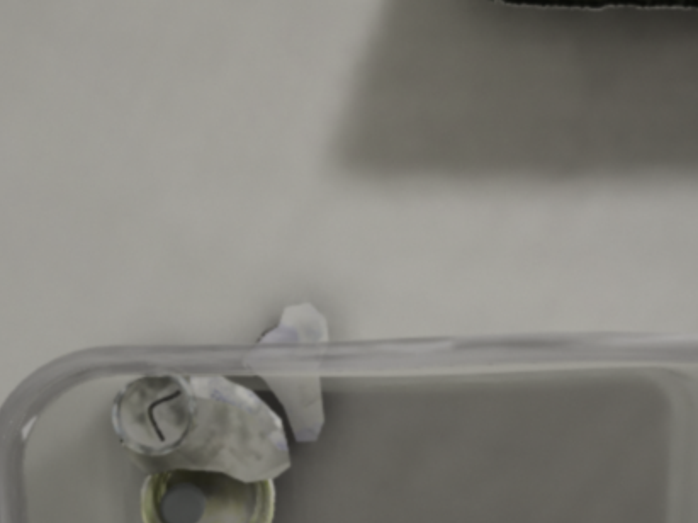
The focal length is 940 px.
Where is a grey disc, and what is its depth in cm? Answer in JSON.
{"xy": [187, 503], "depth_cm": 22.4}
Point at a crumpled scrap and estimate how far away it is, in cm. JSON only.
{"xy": [248, 433], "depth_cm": 22.1}
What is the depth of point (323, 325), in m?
0.22
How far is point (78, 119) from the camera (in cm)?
21.7
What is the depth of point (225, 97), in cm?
21.7
